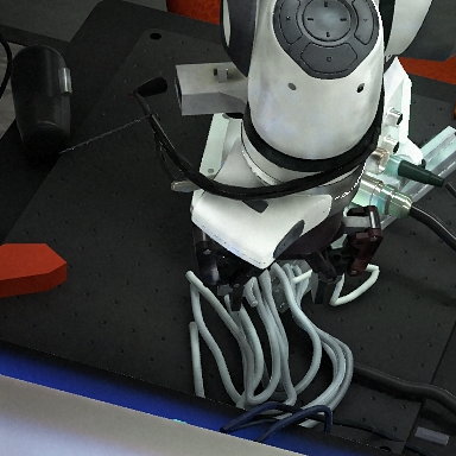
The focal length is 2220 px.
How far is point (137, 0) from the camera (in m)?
3.428
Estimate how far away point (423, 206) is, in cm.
193.7
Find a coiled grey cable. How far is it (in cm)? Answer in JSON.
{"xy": [253, 347], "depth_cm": 175.4}
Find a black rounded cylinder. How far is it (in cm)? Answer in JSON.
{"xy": [39, 124], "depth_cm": 193.7}
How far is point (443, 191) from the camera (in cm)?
195.4
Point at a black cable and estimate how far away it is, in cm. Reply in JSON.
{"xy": [420, 213], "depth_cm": 182.3}
